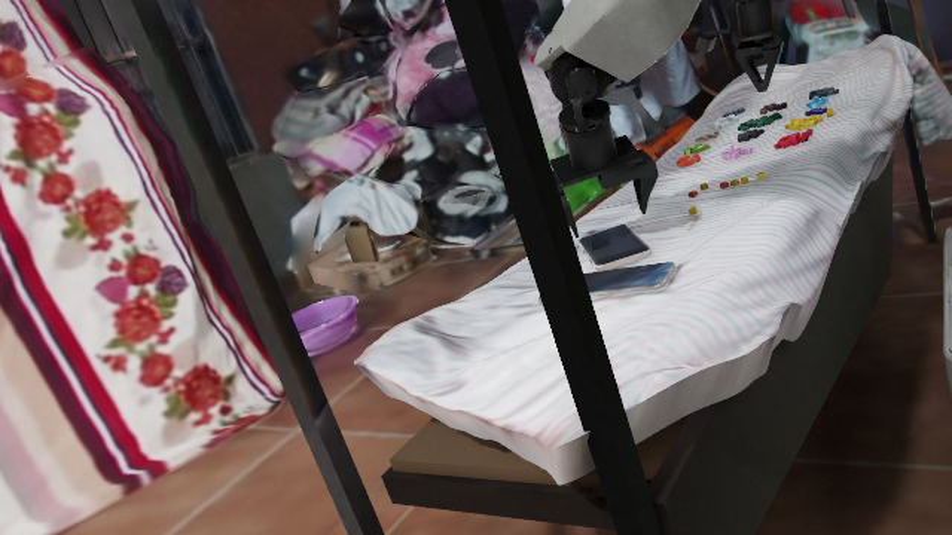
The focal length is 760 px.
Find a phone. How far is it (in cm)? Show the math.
Location: (598, 248)
Edge pixels: (586, 257), (640, 238)
Apparent size = √((640 - 586)² + (257 - 238)²) = 57 px
Physical size ≈ 7.6 cm
Depth = focal length · physical size / apparent size = 760 · 7.6 / 57 = 101.3 cm
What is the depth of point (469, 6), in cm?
46.9
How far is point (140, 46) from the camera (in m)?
0.67
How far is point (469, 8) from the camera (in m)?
0.47
